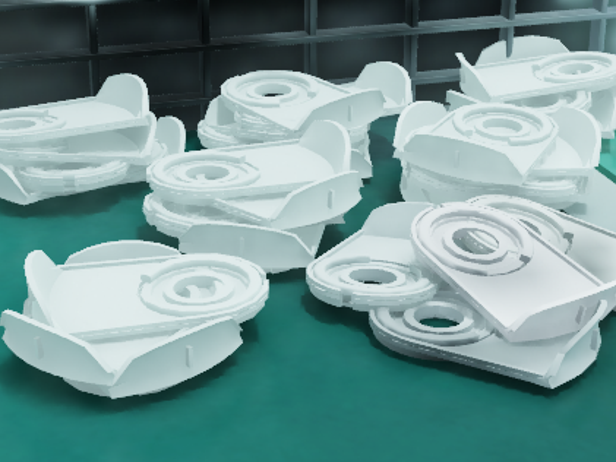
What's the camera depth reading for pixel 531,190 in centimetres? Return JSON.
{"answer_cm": 62.1}
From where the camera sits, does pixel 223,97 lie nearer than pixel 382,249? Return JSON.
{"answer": false}
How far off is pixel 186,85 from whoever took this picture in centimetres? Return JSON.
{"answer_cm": 73.7}
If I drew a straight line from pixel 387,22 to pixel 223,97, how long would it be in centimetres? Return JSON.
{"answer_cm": 10.8}
